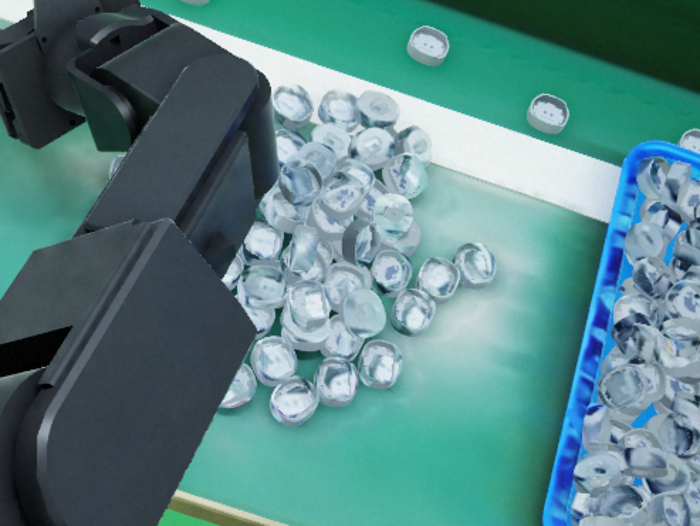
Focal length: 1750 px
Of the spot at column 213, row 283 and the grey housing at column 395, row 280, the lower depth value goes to the spot at column 213, row 283.
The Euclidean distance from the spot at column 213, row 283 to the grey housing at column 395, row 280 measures 0.34 m.
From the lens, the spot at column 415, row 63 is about 1.27 m away.
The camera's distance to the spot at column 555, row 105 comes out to 1.28 m.
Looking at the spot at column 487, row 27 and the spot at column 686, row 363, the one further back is the spot at column 487, row 27.
